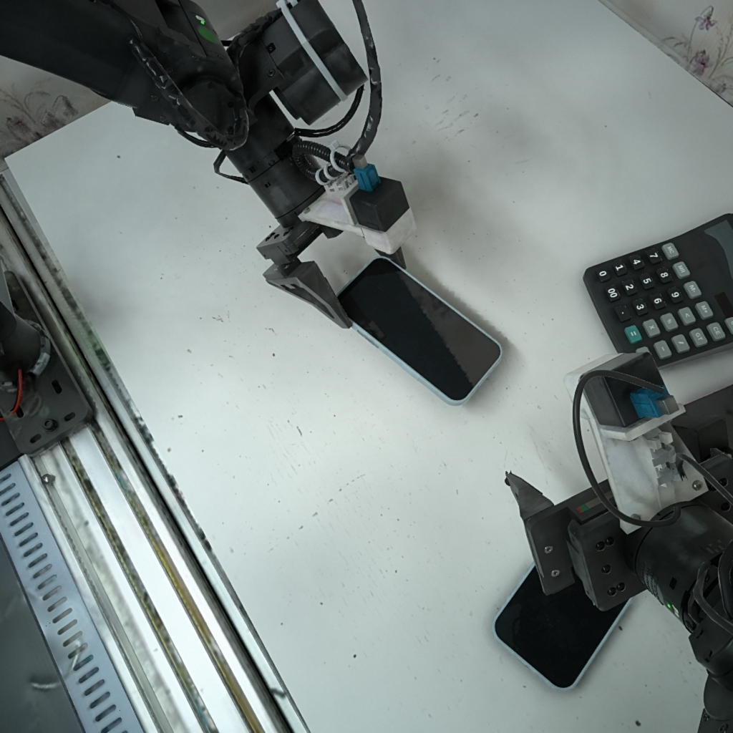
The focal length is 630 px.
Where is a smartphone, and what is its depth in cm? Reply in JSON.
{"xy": [448, 349], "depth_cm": 55.7}
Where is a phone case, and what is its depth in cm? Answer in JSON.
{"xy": [434, 389], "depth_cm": 54.1}
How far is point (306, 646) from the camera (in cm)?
50.8
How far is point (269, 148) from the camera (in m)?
0.486
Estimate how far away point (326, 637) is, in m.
0.510
